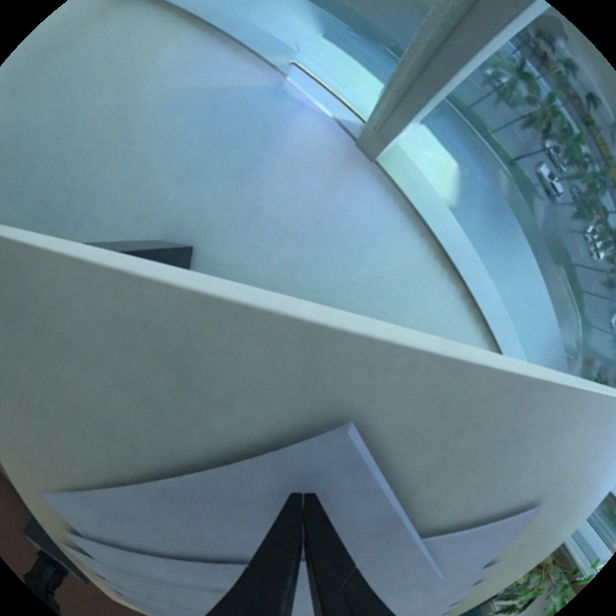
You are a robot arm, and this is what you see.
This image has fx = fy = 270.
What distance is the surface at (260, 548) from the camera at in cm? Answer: 5.0 cm
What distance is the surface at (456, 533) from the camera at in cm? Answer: 10.3 cm
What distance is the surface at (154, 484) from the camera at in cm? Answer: 8.9 cm
